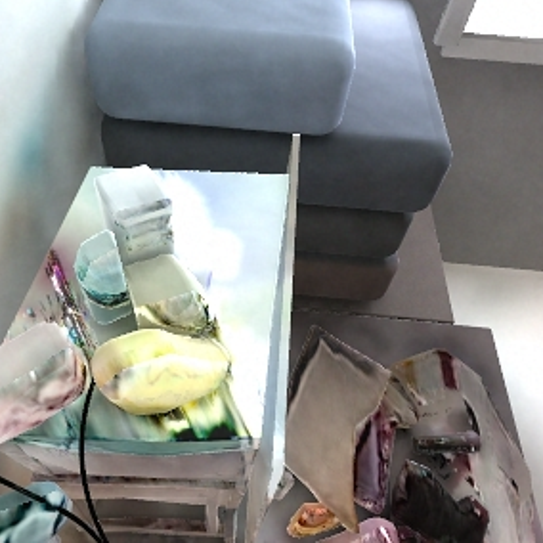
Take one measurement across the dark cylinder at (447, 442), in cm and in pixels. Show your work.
True size ≈ 11.5 cm
Edge pixels: (411, 442), (481, 442)
Apparent size = 481 - 411 = 70 px
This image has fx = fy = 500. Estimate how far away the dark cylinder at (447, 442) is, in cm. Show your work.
Depth = focal length · true size / apparent size = 500 · 11.5 / 70 = 82.1 cm
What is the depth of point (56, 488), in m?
0.382
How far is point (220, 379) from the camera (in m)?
0.415
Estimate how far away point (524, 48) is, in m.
1.053
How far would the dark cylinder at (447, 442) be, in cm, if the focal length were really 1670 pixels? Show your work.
Depth = focal length · true size / apparent size = 1670 · 11.5 / 70 = 274.4 cm
